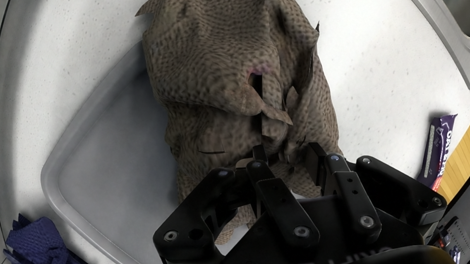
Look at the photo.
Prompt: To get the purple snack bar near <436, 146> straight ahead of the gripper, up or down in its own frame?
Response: It's down.

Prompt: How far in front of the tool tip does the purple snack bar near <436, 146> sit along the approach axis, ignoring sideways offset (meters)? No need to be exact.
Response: 0.04 m or so.

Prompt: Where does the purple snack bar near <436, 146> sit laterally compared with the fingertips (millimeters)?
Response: Something like 223 mm to the right.

